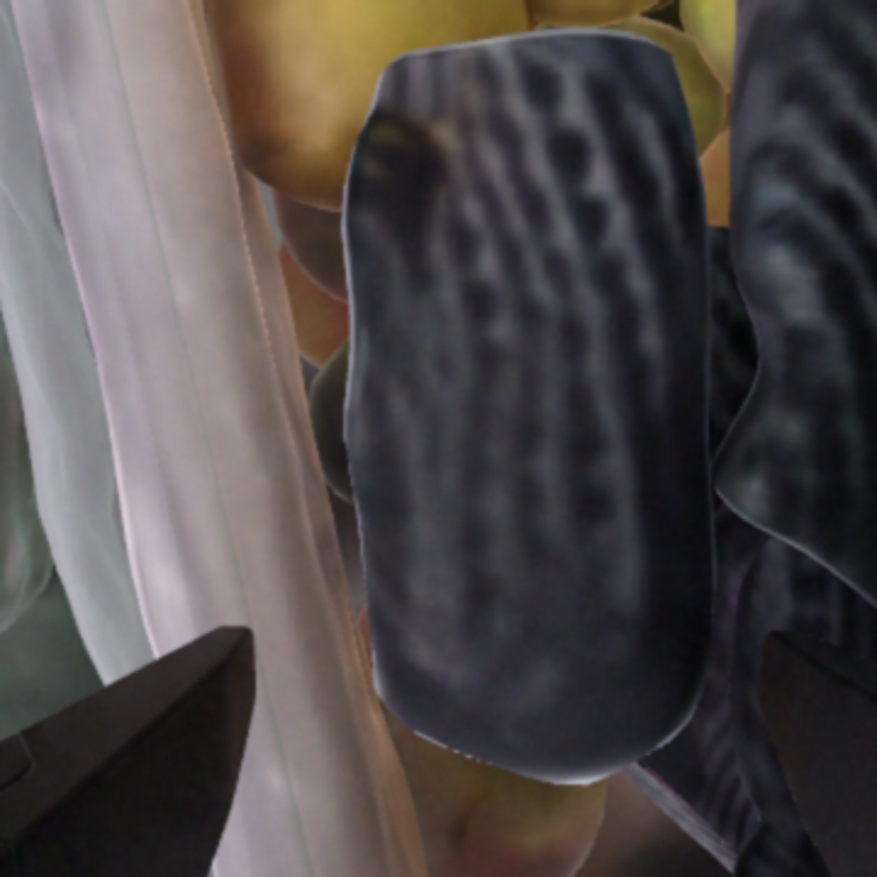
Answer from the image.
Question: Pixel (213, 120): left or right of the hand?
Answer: left

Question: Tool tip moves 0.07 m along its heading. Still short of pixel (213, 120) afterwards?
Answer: no

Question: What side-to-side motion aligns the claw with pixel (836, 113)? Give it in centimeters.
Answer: 4.3 cm to the right

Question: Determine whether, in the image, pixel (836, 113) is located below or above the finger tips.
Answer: above

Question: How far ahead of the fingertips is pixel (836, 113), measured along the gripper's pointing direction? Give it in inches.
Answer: approx. 0.7 in

